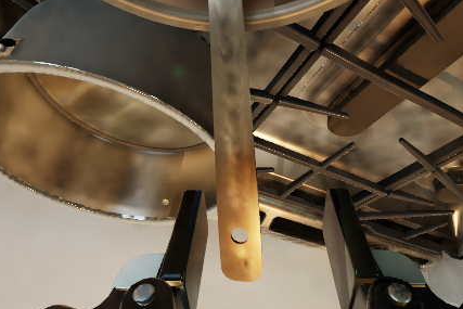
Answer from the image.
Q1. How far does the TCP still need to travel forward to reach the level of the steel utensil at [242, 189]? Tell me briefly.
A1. 0.8 inches from the fingertips.

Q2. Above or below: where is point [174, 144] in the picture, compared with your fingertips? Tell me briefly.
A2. Point [174, 144] appears above the fingertips in the picture.

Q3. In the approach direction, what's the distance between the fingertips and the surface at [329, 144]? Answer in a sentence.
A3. It's 13.0 inches.

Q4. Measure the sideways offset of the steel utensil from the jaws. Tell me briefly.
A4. 0.4 inches left, approximately.

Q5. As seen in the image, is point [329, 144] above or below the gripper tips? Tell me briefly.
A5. Point [329, 144] appears above the gripper tips in the image.

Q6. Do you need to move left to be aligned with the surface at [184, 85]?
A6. Yes.

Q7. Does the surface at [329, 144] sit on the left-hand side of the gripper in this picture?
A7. No.

